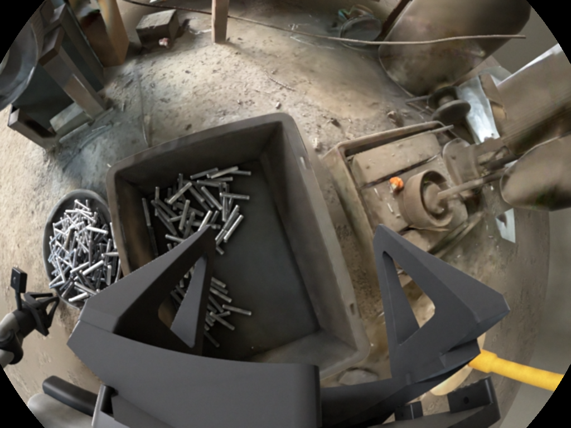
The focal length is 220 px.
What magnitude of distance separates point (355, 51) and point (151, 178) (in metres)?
0.68

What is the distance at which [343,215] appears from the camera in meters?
0.45

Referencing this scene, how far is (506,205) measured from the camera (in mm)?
604

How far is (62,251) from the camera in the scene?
30.0 centimetres

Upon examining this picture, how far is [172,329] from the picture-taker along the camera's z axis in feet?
0.29

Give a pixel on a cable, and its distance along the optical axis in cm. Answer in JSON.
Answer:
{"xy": [315, 35], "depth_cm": 43.3}

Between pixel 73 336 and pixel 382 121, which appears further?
pixel 382 121

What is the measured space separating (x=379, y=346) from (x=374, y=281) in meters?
0.17

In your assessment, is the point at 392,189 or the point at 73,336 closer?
the point at 73,336

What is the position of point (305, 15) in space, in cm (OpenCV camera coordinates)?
(7.0, -68.4, 54.6)

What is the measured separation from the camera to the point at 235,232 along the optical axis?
1.314 ft

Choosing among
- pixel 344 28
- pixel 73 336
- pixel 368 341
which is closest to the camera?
pixel 73 336

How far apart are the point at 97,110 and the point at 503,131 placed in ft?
2.46

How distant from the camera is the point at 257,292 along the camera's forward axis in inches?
15.38

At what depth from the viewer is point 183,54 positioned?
44.4cm

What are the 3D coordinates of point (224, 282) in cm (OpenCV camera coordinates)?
(-11.2, 12.5, 38.3)

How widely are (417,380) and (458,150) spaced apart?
2.016 feet

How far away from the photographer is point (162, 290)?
6.5 centimetres
